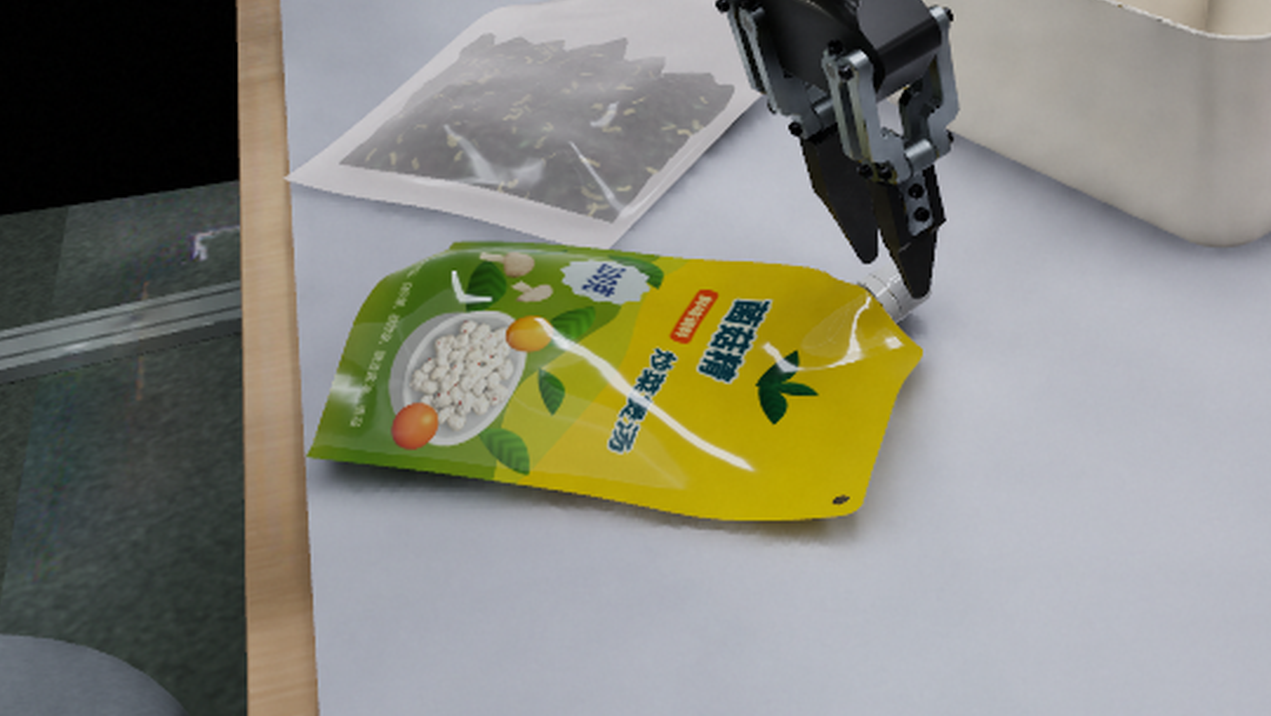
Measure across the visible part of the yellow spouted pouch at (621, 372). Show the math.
True size: about 20.0 cm
Endpoints: (349, 332), (891, 412)
Apparent size = sqrt((891 - 349)^2 + (412 - 332)^2) = 548 px
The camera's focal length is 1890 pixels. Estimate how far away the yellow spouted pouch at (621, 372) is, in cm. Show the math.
Distance from the camera = focal length * true size / apparent size = 1890 * 20.0 / 548 = 69.0 cm
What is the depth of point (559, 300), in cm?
70.9
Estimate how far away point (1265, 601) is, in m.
0.57
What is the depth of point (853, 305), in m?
0.70
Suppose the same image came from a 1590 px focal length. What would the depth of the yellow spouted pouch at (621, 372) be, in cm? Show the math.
Distance from the camera = focal length * true size / apparent size = 1590 * 20.0 / 548 = 58.0 cm
